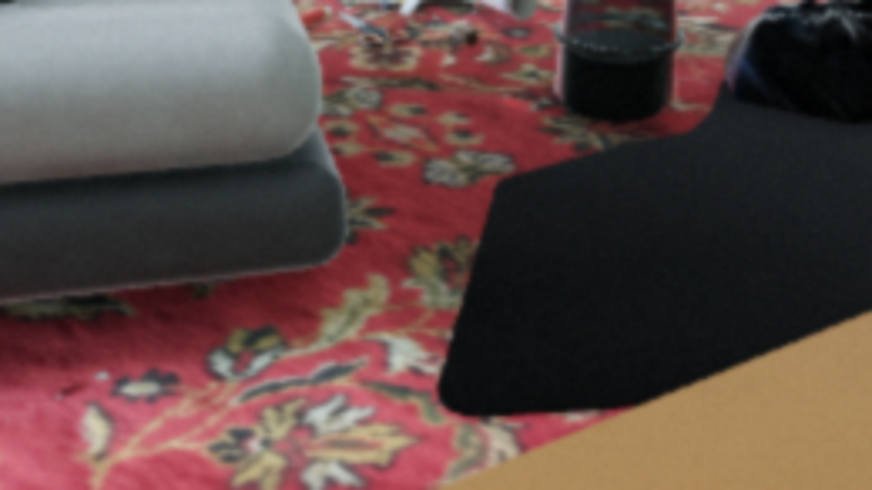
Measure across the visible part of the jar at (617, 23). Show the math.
Real span ≈ 10.4 cm
Edges: (560, 23), (677, 23)
Apparent span = 677 - 560 = 117 px
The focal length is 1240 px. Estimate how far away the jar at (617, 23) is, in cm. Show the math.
Depth = focal length * real span / apparent span = 1240 * 10.4 / 117 = 110.2 cm
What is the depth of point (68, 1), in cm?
69.8
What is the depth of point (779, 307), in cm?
83.7
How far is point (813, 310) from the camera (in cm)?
83.5
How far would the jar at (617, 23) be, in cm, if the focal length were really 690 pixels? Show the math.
Depth = focal length * real span / apparent span = 690 * 10.4 / 117 = 61.3 cm
